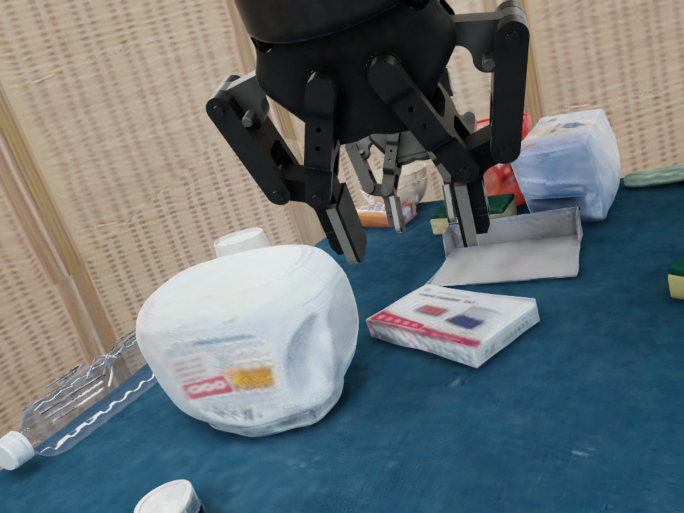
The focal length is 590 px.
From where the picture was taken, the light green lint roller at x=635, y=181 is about 78.8 cm away.
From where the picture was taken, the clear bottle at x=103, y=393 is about 53.8 cm away.
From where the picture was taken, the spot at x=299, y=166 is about 28.9 cm away.
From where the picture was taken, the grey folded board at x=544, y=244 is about 68.0 cm away.
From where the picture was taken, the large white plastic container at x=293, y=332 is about 41.4 cm away.
